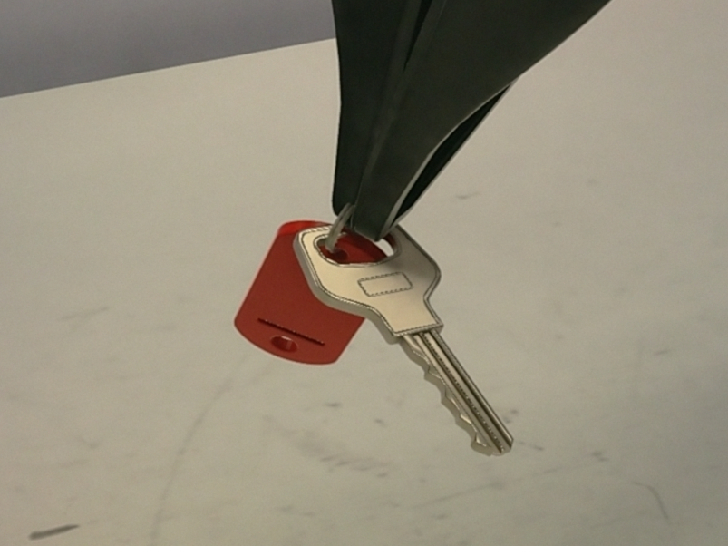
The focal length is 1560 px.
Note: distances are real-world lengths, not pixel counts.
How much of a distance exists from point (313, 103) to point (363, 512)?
310 millimetres

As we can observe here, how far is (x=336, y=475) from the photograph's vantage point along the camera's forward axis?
0.42m

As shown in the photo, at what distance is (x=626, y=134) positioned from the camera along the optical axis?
0.63 metres

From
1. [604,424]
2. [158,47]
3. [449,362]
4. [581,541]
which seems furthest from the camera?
[158,47]

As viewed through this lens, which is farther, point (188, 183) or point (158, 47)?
point (158, 47)

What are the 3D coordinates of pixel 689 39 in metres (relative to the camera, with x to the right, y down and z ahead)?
(0.152, -0.109, 0.724)

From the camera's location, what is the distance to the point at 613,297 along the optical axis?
50.4 cm

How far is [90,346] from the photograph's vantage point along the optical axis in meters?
0.50

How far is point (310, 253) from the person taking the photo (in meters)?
0.26

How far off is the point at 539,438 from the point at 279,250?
183 mm

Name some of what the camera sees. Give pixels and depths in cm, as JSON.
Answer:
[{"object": "key", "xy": [305, 307], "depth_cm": 28.5}]

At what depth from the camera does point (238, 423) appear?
1.489 ft

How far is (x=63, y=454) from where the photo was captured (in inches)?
17.57

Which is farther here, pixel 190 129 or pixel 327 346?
pixel 190 129

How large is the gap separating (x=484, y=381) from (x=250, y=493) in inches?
3.29

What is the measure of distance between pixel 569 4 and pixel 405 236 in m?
0.07

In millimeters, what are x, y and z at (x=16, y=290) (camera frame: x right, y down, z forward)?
(-121, 6, 544)

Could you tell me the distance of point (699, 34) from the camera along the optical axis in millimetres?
730
